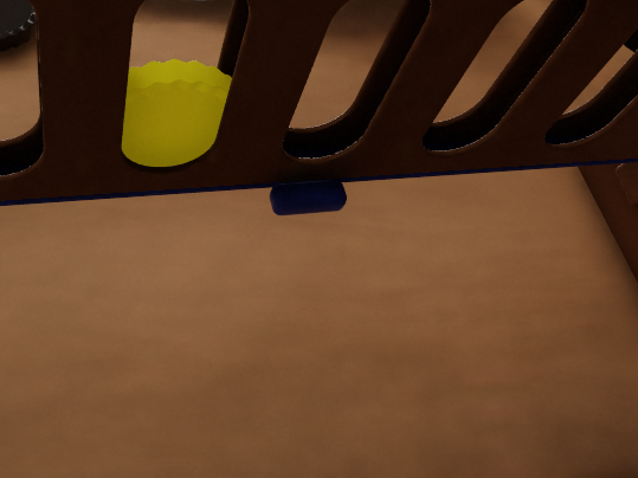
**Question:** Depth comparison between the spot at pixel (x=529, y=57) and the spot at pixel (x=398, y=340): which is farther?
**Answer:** the spot at pixel (x=398, y=340)

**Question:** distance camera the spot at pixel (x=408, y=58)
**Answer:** 143 mm

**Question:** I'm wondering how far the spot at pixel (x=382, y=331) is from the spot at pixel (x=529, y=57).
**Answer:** 85 mm

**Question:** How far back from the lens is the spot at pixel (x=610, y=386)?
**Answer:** 224 mm

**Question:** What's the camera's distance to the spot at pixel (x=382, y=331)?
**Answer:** 211 mm

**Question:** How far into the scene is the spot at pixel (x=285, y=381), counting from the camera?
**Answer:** 194 mm

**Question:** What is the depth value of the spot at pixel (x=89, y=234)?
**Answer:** 200 mm

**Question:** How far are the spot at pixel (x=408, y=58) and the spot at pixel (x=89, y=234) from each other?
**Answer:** 105 mm

